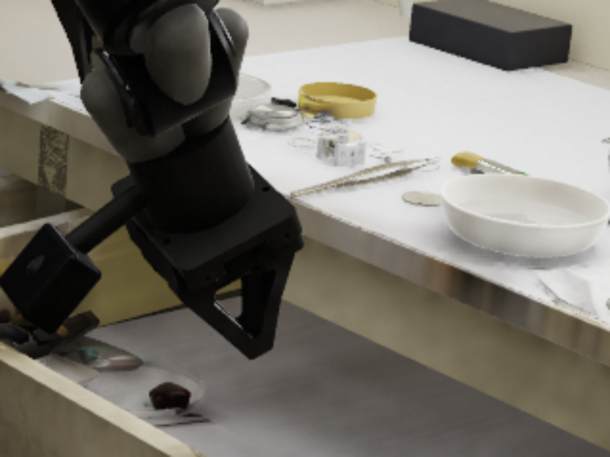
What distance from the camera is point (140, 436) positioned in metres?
1.19

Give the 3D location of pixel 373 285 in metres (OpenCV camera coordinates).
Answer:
(0.043, 0.036, 1.321)

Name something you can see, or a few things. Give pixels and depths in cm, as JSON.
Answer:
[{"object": "black rectangular box", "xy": [494, 41], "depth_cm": 173.1}, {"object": "white dish", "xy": [494, 209], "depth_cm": 133.1}, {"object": "yellow ring", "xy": [341, 96], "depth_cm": 159.3}]

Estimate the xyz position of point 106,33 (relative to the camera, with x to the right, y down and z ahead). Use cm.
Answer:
(-8.7, -8.6, 92.9)

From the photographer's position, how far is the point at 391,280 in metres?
1.31

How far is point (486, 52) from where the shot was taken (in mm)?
1739

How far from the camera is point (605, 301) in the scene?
1.22 meters

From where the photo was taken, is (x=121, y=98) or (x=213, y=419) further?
(x=213, y=419)

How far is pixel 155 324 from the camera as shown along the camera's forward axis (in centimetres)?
161.0

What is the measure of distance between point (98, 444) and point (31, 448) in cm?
7.0

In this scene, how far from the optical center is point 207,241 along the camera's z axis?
3.419ft

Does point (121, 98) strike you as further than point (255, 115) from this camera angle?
No

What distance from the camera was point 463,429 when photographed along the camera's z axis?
1472 mm

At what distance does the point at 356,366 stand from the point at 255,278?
456 millimetres

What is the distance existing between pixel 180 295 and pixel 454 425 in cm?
45.9

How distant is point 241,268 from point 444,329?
0.808 feet

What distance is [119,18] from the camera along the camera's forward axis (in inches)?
36.24
